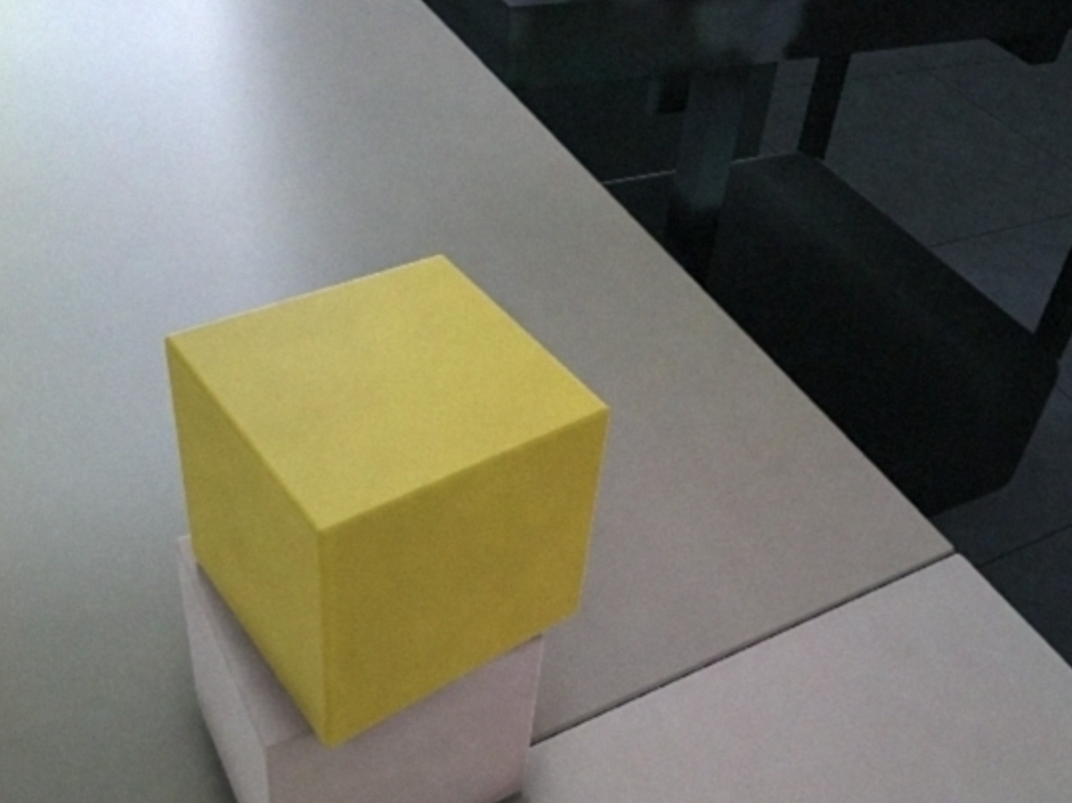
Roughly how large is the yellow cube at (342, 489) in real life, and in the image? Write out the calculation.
Actual size ≈ 8.7 cm
Edge pixels: (203, 567), (565, 366)
Apparent size = √((565 - 203)² + (567 - 366)²) = 414 px
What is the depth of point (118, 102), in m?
0.511
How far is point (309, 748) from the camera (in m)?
0.228
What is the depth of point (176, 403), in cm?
22.4
